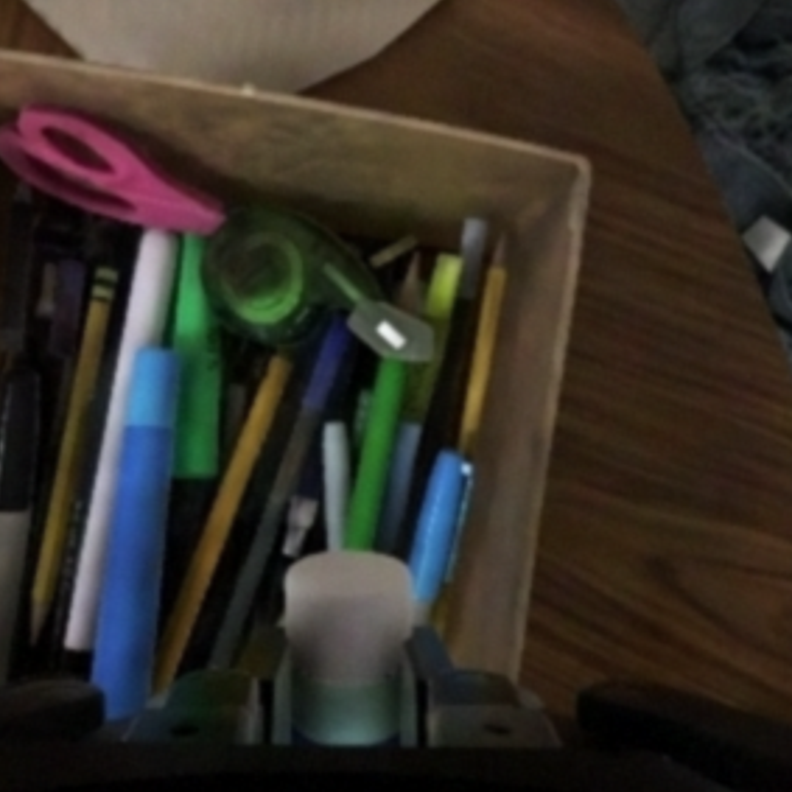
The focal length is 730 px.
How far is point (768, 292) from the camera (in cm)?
70.3
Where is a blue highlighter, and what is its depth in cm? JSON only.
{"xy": [130, 647], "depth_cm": 21.9}
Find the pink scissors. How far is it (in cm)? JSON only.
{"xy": [155, 205], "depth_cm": 24.9}
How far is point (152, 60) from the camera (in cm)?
30.3
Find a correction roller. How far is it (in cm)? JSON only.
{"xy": [272, 272], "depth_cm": 24.6}
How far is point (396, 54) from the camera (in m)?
0.310
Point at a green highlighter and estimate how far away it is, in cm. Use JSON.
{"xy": [194, 437], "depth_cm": 24.5}
